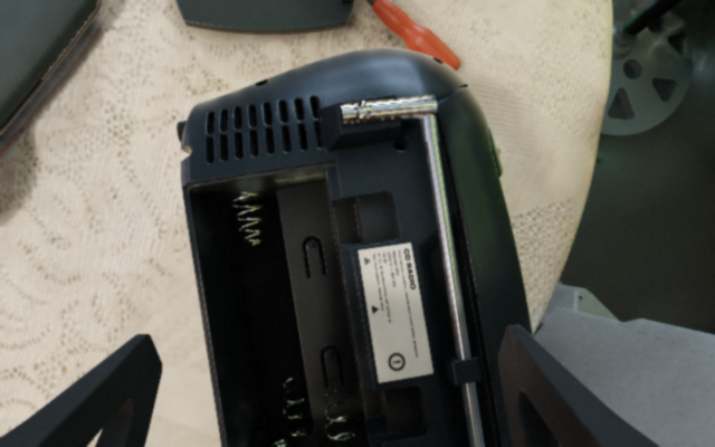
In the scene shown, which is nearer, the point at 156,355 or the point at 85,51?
the point at 156,355

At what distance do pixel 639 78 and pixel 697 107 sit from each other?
8.91 inches

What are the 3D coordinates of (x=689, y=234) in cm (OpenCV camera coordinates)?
(98.7, 3.2, 131.5)

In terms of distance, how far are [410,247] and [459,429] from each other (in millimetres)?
69

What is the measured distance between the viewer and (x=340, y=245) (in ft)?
0.574

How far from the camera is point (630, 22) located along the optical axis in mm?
1232

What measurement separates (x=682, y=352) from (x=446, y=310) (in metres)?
0.322

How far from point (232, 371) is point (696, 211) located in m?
1.557

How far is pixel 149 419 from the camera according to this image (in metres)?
0.110

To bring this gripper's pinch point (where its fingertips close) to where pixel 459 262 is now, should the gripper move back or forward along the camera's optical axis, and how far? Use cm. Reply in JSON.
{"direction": "forward", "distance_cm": 4.8}

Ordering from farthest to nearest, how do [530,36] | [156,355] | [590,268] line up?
[590,268]
[530,36]
[156,355]

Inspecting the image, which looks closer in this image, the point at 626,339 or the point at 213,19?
the point at 213,19

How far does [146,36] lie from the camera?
0.349 metres

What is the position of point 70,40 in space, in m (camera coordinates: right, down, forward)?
(-0.210, -0.134, 0.324)

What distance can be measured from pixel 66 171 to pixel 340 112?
0.938ft

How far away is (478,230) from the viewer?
6.41 inches

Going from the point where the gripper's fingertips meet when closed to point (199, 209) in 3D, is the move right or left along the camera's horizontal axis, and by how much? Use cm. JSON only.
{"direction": "left", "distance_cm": 5.6}

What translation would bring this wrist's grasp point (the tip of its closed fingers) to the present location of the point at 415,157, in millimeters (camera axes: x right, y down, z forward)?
(29, -56, 49)

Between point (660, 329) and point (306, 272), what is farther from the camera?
point (660, 329)

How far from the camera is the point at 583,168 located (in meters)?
0.384

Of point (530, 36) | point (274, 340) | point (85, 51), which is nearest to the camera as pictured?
point (274, 340)

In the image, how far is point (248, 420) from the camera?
201mm

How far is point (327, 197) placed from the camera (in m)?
0.202

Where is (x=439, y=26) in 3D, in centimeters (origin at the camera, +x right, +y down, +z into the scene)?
(6.9, -16.7, 37.5)

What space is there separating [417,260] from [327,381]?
8.7cm

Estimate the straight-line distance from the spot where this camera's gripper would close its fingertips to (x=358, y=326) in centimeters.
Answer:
4.3

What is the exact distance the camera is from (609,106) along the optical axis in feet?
4.163
